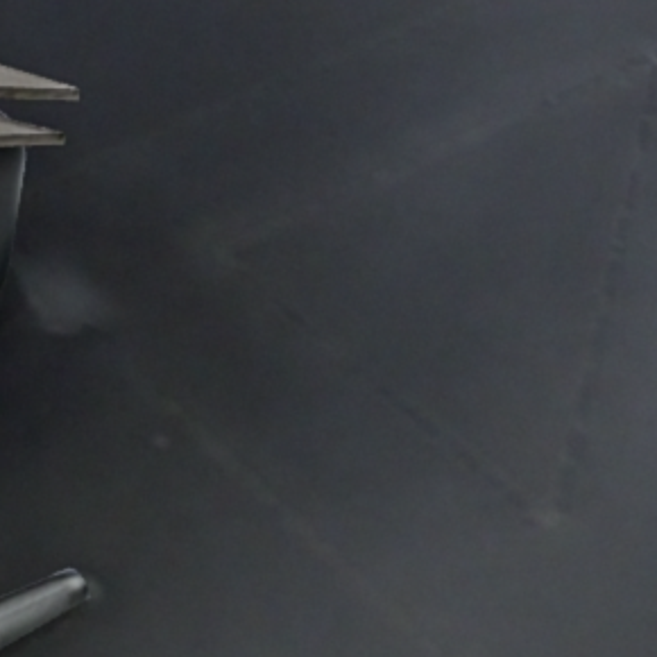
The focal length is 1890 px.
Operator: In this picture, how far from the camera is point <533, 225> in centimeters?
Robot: 26.8
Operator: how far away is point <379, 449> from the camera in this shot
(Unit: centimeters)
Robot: 22.9
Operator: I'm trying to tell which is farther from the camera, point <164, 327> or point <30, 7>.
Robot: point <30, 7>
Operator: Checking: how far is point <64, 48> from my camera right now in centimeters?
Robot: 27.5
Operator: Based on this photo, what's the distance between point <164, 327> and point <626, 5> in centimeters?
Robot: 11.7
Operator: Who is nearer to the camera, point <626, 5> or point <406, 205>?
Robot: point <406, 205>
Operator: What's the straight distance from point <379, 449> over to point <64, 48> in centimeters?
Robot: 8.4
